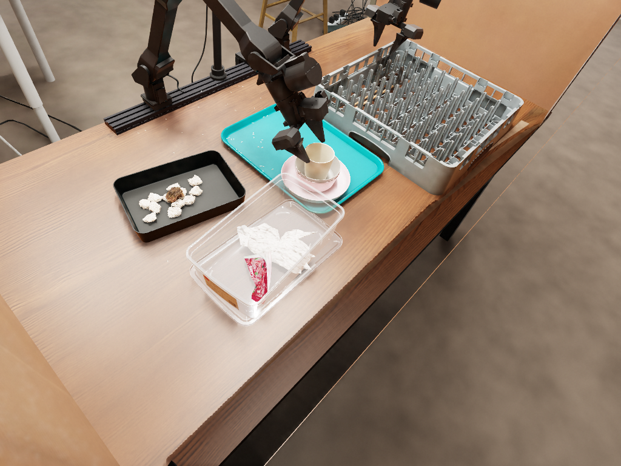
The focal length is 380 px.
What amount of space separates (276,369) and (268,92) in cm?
90.0

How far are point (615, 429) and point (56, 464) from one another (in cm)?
189.3

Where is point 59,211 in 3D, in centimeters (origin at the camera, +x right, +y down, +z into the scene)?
(-57.8, -5.0, 88.5)

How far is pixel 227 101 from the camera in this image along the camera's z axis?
120.8 centimetres

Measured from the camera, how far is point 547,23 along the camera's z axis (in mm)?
1267

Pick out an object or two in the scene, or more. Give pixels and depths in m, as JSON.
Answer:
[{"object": "black bin", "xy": [216, 185], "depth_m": 0.987}, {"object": "red plastic wrapper", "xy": [259, 266], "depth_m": 0.830}, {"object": "grey dishwasher rack", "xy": [484, 108], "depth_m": 1.326}]

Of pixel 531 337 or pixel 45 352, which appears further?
pixel 531 337

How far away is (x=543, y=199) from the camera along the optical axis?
7.335ft

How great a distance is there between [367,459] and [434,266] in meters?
0.911

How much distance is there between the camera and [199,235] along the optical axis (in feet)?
2.924

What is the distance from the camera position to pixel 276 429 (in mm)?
1345

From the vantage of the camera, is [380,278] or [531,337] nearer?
[380,278]

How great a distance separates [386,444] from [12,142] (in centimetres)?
229.0

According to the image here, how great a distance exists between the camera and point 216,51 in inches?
46.18

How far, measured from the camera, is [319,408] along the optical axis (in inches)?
55.20

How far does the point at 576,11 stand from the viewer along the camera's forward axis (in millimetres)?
1198

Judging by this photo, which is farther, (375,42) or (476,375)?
(476,375)

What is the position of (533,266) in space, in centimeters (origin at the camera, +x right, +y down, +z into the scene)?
(111.7, 16.9, 192.4)
